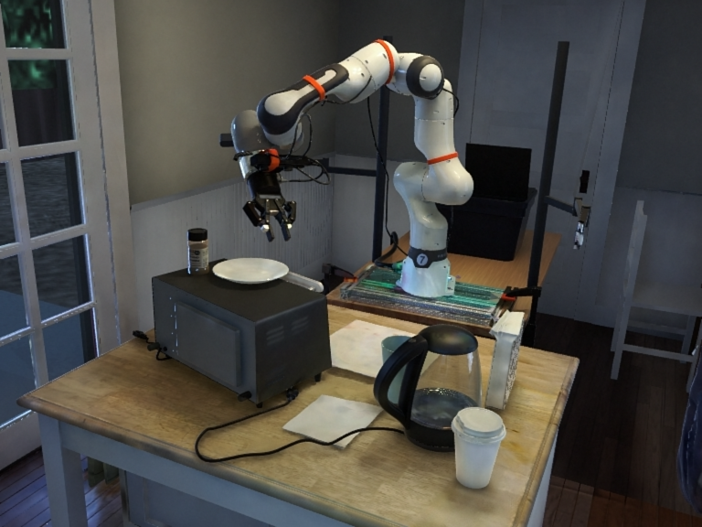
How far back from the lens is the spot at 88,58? I'd estimate 8.5 feet.
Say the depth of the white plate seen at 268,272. 5.1 feet.
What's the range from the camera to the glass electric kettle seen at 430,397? Roughly 3.9 feet.
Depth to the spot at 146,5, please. Roughly 9.3 feet.
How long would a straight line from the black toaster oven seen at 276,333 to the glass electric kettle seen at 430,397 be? I'd say 1.1 feet.
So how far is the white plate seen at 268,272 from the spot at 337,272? Straight line: 2.0 feet.
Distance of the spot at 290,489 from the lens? Its depth is about 3.7 feet.
